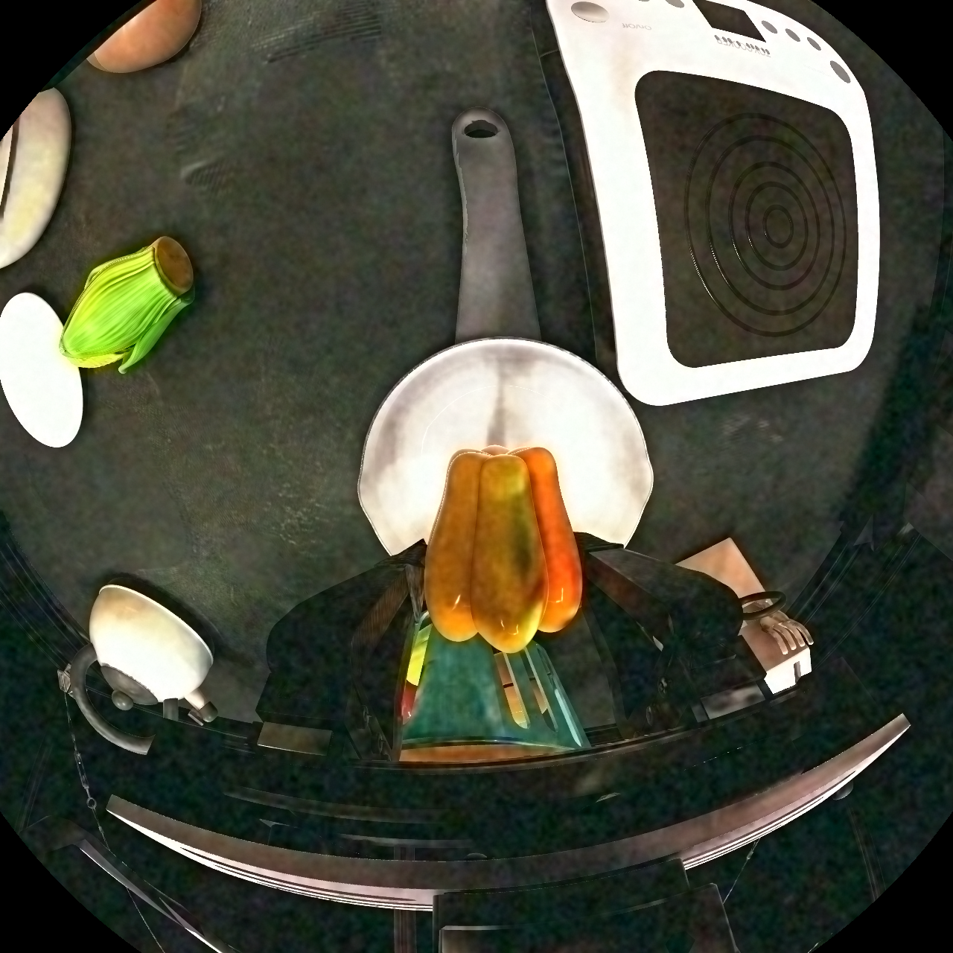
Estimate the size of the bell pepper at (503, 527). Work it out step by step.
Physical span ≈ 6.1 cm
Edges: (503, 446), (503, 652)
Apparent span = 652 − 446 = 206 px
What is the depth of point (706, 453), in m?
0.20
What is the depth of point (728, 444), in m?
0.20
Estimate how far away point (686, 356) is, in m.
0.13
